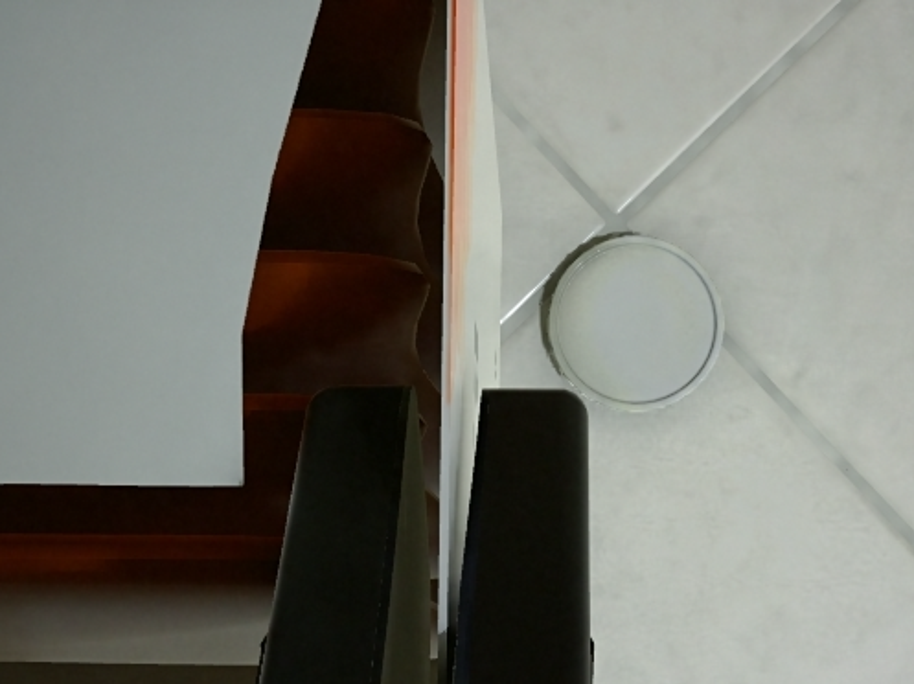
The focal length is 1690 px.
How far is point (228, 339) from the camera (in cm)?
10.6
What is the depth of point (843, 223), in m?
0.277
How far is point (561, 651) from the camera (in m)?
0.091
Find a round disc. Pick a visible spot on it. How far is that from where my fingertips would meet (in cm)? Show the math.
Where the fingertips would meet: pixel (451, 504), depth ≈ 11.7 cm
Round disc: pixel (624, 317), depth ≈ 27.2 cm
Ahead = object depth - fingertip depth = 27.2 - 11.7 = 15.5 cm
Right of the fingertips ≈ 1.8 cm
Down from the fingertips ≈ -2.4 cm
Distance = √(ahead² + right² + down²) = √(15.5² + 1.8² + (-2.4)²) = 15.8 cm
